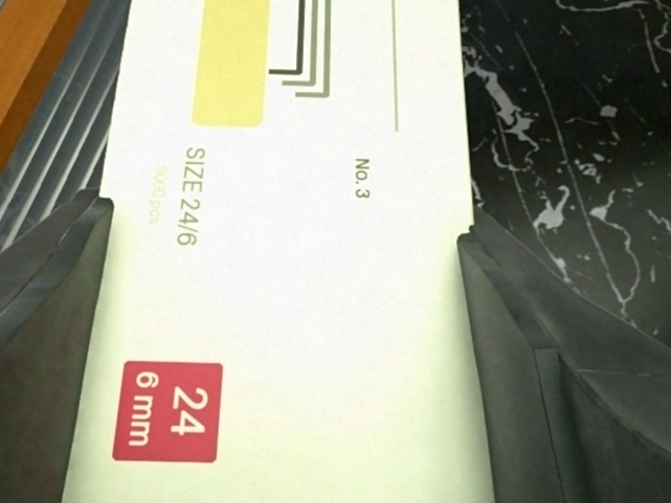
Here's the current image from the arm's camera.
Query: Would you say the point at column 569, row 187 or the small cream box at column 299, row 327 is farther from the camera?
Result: the point at column 569, row 187
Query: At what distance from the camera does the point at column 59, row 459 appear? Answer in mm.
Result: about 111 millimeters
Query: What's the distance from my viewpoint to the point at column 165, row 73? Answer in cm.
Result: about 14.5 centimeters
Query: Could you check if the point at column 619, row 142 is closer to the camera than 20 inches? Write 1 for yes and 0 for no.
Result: 1
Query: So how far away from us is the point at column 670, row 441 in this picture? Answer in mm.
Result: about 73 millimeters
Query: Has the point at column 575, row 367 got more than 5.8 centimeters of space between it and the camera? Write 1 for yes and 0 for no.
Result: 1
